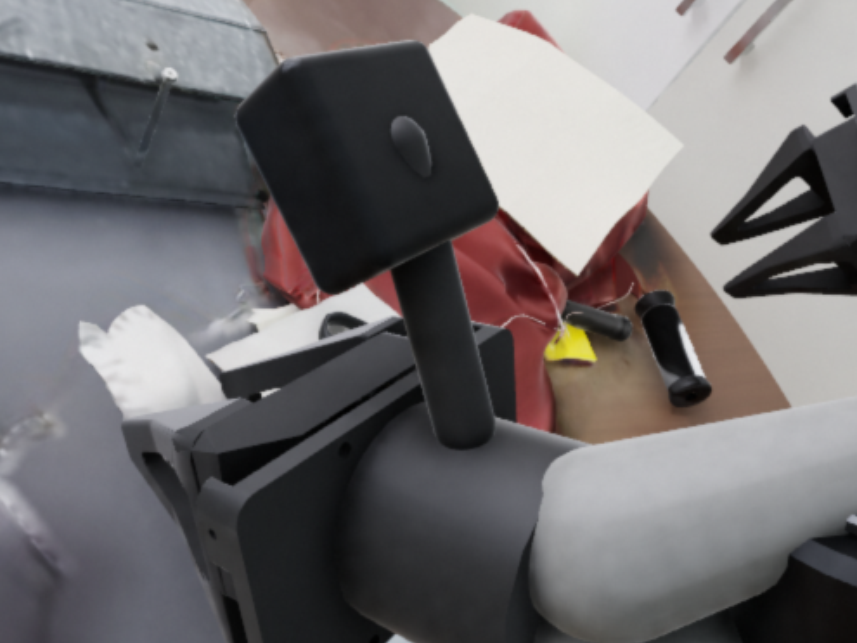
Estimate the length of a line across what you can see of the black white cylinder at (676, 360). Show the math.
Physical span ≈ 8.6 cm
Edge pixels: (648, 293), (695, 405)
Span in the image = √((695 − 648)² + (405 − 293)²) = 121 px
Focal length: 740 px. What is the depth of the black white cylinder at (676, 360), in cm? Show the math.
Distance from the camera = focal length × physical span ÷ span in the image = 740 × 8.6 ÷ 121 = 52.6 cm
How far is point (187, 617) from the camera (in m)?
0.274
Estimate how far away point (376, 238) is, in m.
0.133
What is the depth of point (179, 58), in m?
0.363
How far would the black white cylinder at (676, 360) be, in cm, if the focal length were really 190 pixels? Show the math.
Distance from the camera = focal length × physical span ÷ span in the image = 190 × 8.6 ÷ 121 = 13.5 cm
